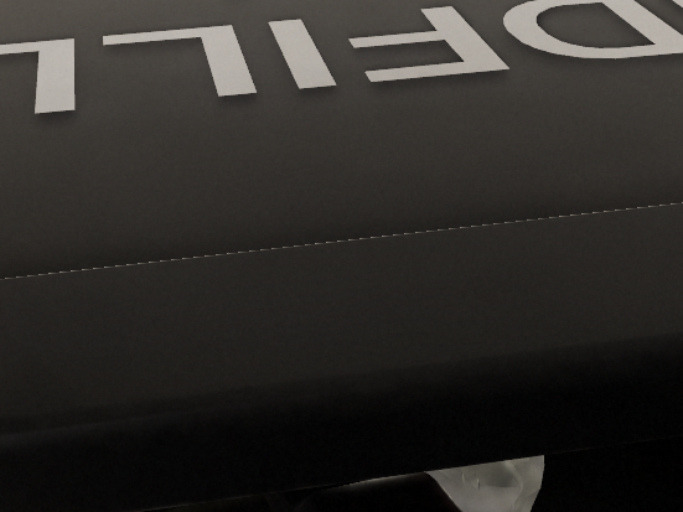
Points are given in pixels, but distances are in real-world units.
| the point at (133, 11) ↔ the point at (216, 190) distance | 42 mm. |
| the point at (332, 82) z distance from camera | 97 mm. |
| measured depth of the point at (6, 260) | 73 mm. |
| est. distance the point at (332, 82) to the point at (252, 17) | 20 mm. |
